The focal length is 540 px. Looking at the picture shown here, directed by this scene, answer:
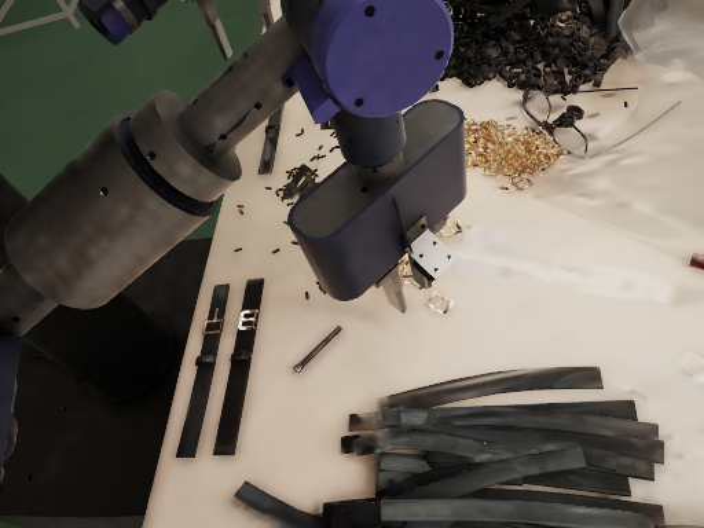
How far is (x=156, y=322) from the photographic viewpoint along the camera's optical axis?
1081mm

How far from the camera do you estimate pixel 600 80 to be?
26.82 inches

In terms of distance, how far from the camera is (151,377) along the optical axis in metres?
1.007

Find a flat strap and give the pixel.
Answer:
[271,143]

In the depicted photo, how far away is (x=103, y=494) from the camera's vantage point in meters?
0.906

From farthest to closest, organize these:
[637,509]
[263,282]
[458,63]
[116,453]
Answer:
[116,453] → [458,63] → [263,282] → [637,509]

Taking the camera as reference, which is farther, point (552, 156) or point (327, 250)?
point (552, 156)

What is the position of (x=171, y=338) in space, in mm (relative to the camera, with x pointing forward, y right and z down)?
(1050, -354, 147)

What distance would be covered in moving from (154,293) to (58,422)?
0.990 feet

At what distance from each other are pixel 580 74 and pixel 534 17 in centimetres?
13.4

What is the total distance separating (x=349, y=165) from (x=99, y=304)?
7.70 inches

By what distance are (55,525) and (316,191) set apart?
0.953 m

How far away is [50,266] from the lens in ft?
0.943

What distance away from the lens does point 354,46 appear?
216mm

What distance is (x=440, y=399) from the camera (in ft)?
1.623

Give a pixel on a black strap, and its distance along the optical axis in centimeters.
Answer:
[230, 433], 51.7 centimeters

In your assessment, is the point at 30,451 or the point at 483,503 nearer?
the point at 483,503

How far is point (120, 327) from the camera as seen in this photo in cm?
91.1

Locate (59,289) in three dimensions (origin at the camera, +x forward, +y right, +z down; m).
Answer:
(0.295, -0.161, 0.014)

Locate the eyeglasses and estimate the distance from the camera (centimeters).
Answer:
(538, 103), 68.0 centimeters
